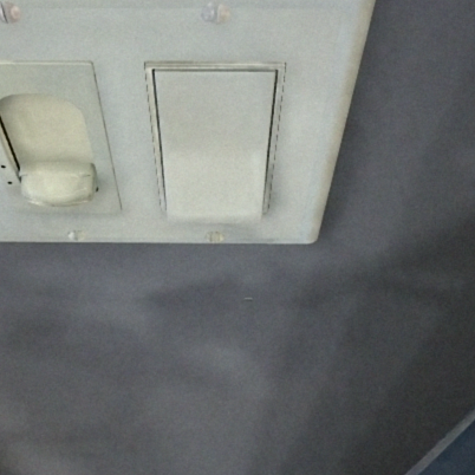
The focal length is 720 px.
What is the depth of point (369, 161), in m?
0.21
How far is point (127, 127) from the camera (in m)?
0.19
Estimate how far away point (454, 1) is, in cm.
16.0
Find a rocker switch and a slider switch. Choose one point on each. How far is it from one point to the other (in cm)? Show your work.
Rocker switch: pixel (200, 181), depth: about 20.7 cm
Slider switch: pixel (75, 190), depth: about 20.6 cm
Difference in the image plane: about 3.6 cm
Depth difference = 20.7 - 20.6 = 0.1 cm
Straight-line distance = sqrt(difference in the image plane^2 + depth difference^2) = sqrt(3.6^2 + 0.1^2) = 3.6 cm
